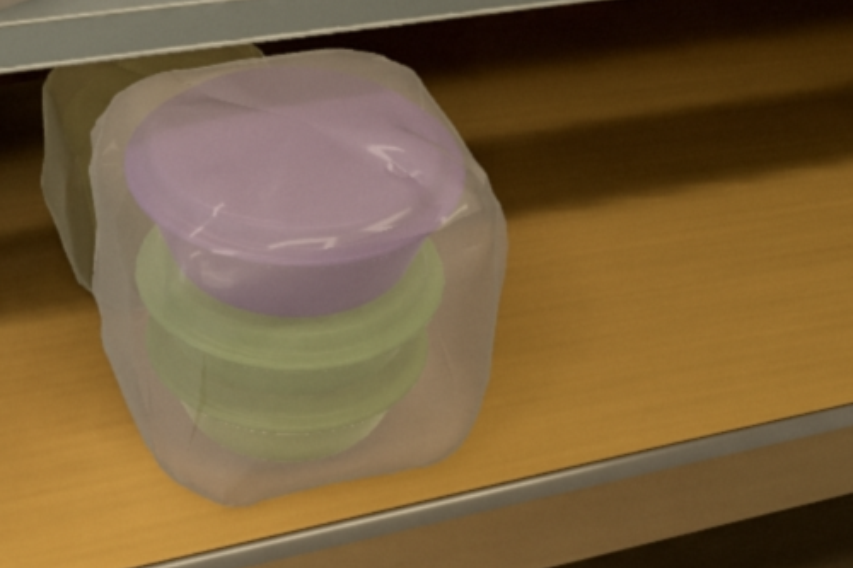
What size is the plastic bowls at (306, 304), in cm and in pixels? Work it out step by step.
Actual size ~ 24.5 cm
Edges: (267, 56), (334, 482)
Size in the image = sqrt((334 - 267)**2 + (482 - 56)**2) = 431 px
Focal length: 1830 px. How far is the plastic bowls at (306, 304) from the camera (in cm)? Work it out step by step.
Depth = focal length * actual size / size in the image = 1830 * 24.5 / 431 = 104.0 cm
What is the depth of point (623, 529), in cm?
109.8
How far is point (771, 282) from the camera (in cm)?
125.6
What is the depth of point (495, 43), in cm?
148.4
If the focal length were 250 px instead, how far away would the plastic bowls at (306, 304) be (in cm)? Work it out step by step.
Depth = focal length * actual size / size in the image = 250 * 24.5 / 431 = 14.2 cm
